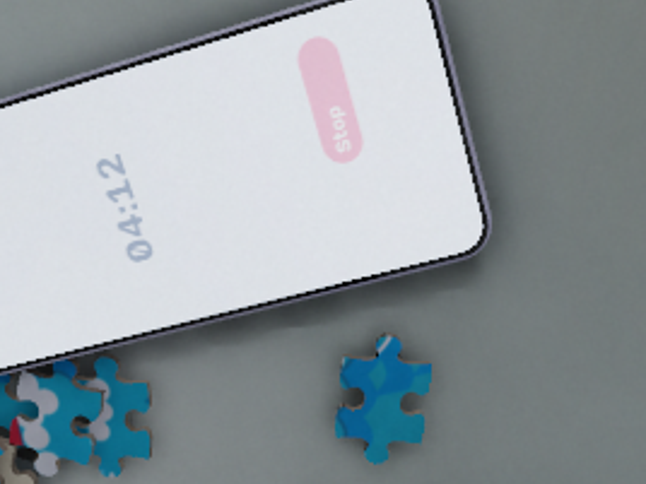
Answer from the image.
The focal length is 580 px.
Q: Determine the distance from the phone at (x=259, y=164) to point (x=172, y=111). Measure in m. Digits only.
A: 0.029
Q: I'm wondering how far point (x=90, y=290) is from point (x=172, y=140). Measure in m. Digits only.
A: 0.053
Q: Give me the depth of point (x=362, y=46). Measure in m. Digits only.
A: 0.154
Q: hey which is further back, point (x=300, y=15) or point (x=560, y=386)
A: point (x=560, y=386)
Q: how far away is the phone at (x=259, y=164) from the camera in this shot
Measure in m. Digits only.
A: 0.165
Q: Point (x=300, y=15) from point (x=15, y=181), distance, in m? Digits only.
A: 0.097
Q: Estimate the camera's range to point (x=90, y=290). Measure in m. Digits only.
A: 0.180
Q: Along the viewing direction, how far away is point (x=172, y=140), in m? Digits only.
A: 0.166
